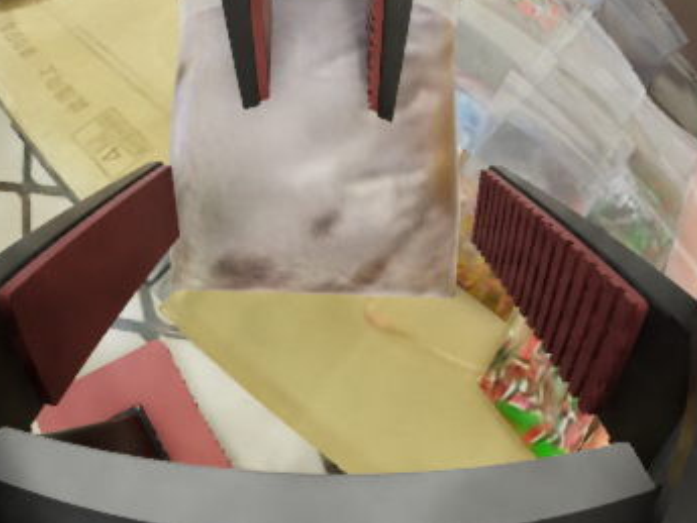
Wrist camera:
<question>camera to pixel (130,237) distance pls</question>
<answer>83 mm</answer>
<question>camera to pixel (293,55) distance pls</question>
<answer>119 mm</answer>
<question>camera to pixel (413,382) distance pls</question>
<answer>346 mm</answer>
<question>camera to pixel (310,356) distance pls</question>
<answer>337 mm</answer>
